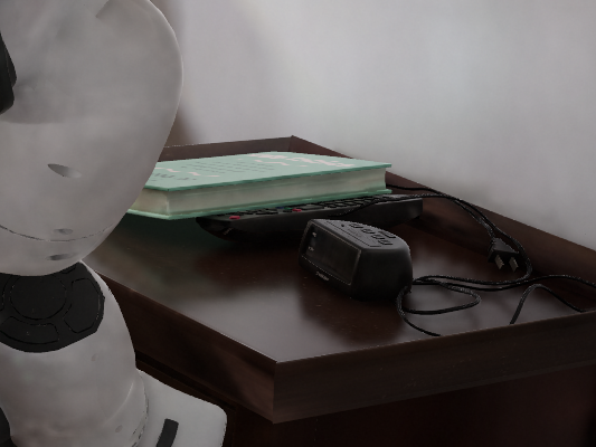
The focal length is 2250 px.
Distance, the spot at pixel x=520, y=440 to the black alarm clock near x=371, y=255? About 0.18 meters.
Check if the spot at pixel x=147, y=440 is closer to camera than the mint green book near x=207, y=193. Yep
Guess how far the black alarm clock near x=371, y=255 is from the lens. About 1.68 meters.
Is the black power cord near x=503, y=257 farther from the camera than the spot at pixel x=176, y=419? Yep
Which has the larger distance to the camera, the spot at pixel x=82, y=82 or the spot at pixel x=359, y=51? That would be the spot at pixel x=359, y=51.
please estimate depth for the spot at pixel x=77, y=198 Looks like 1.08 meters.
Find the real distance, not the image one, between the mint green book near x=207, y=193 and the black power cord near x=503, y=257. It comes to 0.24 meters.
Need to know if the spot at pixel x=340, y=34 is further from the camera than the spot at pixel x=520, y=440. Yep
